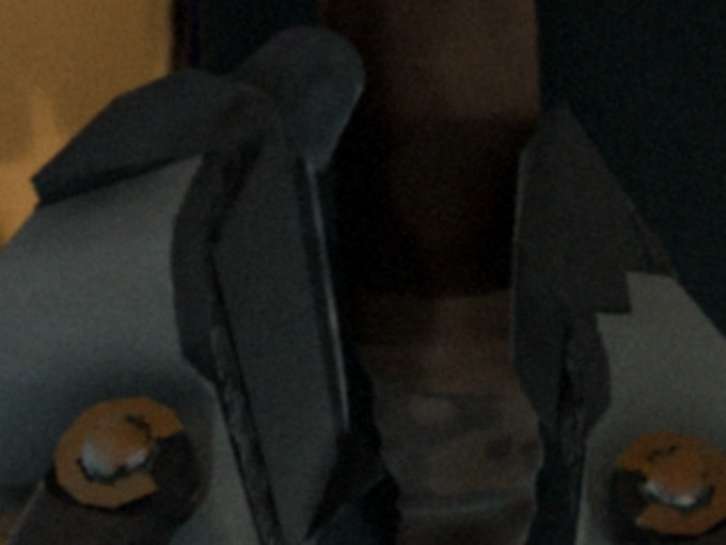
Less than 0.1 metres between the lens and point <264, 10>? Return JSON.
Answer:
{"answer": false}
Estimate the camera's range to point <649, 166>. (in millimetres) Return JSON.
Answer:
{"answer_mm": 169}
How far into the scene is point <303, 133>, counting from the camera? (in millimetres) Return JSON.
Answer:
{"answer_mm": 100}
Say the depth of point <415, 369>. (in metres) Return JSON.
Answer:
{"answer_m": 0.148}
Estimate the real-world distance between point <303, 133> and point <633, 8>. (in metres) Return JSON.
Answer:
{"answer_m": 0.073}
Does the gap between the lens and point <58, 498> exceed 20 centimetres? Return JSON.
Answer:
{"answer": false}
